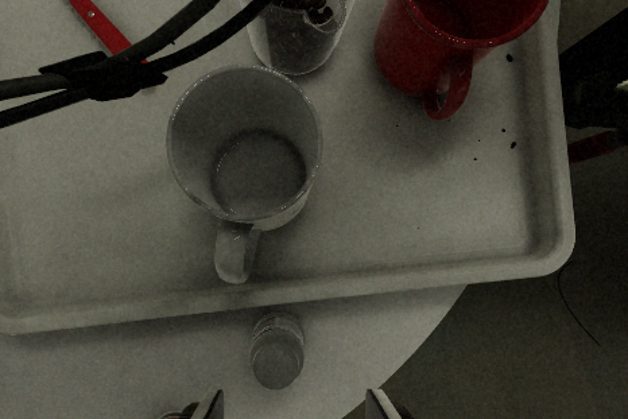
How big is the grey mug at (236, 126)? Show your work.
Physical size ≈ 9.8 cm
Opposite edges: (211, 70), (282, 226)
Size in pixels = √((282 - 211)² + (226 - 70)²) = 171 px
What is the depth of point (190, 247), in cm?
27.5
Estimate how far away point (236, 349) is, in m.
0.282
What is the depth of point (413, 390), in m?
1.019
